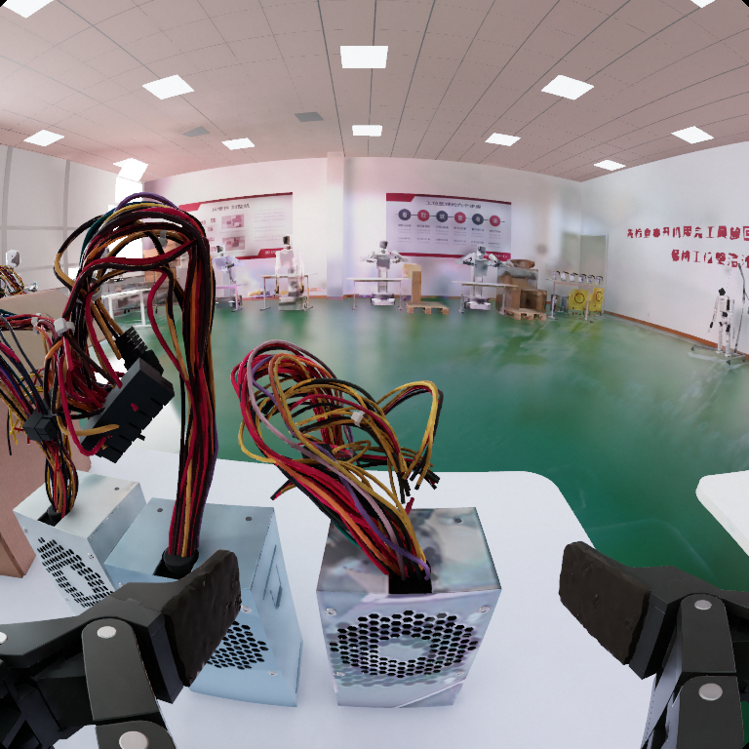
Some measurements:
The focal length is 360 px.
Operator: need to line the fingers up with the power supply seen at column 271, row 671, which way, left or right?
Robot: left
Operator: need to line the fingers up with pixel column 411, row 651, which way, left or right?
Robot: right
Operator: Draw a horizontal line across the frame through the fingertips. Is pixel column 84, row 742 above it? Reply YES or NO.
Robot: NO
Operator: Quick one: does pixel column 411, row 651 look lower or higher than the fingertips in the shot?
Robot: lower
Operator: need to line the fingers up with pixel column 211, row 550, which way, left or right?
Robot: left
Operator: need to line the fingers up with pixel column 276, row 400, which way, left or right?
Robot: left
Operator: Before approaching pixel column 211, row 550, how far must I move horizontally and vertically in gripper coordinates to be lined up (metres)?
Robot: left: 0.091 metres, then down: 0.023 metres
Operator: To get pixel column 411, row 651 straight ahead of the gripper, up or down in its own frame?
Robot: down
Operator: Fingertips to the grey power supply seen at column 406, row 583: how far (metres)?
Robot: 0.057 metres
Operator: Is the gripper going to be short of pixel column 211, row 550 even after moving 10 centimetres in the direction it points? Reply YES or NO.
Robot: NO
